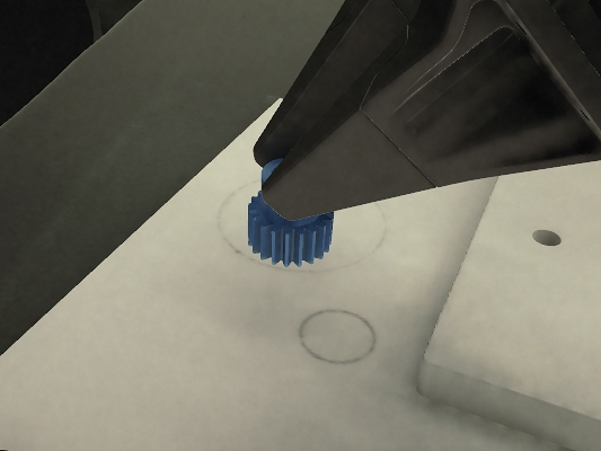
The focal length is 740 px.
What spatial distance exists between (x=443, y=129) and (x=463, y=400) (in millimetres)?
82

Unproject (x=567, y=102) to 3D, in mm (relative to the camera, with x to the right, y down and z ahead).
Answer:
(53, -24, 148)

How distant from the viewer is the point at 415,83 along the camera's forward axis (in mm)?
146

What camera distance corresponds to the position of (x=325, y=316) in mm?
232

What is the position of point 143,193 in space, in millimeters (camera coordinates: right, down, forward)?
(-63, -13, 295)

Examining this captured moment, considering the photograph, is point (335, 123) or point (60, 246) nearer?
point (335, 123)

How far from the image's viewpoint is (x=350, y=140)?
157mm

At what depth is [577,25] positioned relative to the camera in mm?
124

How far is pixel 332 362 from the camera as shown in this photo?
216mm

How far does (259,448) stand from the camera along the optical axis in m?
0.189

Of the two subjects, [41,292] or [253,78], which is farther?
[253,78]

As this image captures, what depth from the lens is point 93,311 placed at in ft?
0.746

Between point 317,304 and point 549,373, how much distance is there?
0.073 metres

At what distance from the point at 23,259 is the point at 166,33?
0.219 metres

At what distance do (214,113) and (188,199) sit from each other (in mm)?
85

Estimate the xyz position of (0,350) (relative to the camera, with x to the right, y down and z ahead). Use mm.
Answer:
(-91, 38, 221)

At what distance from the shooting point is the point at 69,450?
0.608 ft

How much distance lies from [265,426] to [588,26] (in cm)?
12.5

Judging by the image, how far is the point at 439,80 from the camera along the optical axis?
15.0cm

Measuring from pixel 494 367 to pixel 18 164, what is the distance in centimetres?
20.8

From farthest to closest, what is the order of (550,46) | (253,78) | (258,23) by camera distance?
(258,23)
(253,78)
(550,46)

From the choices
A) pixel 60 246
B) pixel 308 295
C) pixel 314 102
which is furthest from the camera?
pixel 60 246

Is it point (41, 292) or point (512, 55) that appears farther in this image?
point (41, 292)
